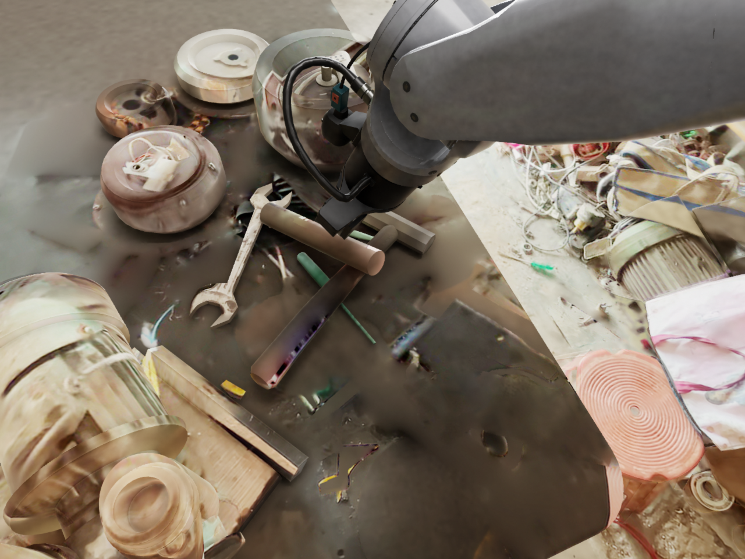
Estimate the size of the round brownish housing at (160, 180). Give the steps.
True size: about 15.4 cm
Opposite edges: (105, 197), (221, 162)
Apparent size = sqrt((221 - 105)^2 + (197 - 162)^2) = 121 px
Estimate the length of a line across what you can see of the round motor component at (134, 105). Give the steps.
True size: about 11.4 cm
Opposite edges: (97, 116), (169, 95)
Apparent size = sqrt((169 - 97)^2 + (116 - 95)^2) = 75 px
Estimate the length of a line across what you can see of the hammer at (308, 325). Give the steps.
True size: about 3.3 cm
Opposite edges: (295, 315), (317, 332)
Apparent size = sqrt((317 - 295)^2 + (332 - 315)^2) = 28 px
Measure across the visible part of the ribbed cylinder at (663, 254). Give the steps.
True size: about 28.7 cm
Opposite edges: (618, 283), (701, 231)
Apparent size = sqrt((701 - 618)^2 + (283 - 231)^2) = 98 px
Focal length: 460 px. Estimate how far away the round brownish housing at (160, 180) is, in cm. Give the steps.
Distance = focal length * true size / apparent size = 460 * 15.4 / 121 = 58.5 cm
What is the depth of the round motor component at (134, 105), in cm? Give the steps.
Distance = focal length * true size / apparent size = 460 * 11.4 / 75 = 69.9 cm
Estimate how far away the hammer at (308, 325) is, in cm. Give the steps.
Distance = focal length * true size / apparent size = 460 * 3.3 / 28 = 54.2 cm
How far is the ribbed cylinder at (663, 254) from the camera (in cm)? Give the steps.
Distance = focal length * true size / apparent size = 460 * 28.7 / 98 = 134.7 cm
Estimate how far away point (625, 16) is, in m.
0.192
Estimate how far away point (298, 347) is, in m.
0.518
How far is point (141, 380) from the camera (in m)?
0.413
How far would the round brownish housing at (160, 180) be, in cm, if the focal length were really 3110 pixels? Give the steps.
Distance = focal length * true size / apparent size = 3110 * 15.4 / 121 = 395.8 cm
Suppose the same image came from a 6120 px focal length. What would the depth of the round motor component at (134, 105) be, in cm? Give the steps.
Distance = focal length * true size / apparent size = 6120 * 11.4 / 75 = 930.2 cm
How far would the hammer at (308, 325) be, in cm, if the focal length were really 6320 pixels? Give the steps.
Distance = focal length * true size / apparent size = 6320 * 3.3 / 28 = 744.9 cm
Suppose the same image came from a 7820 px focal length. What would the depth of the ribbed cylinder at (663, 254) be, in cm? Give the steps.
Distance = focal length * true size / apparent size = 7820 * 28.7 / 98 = 2290.1 cm
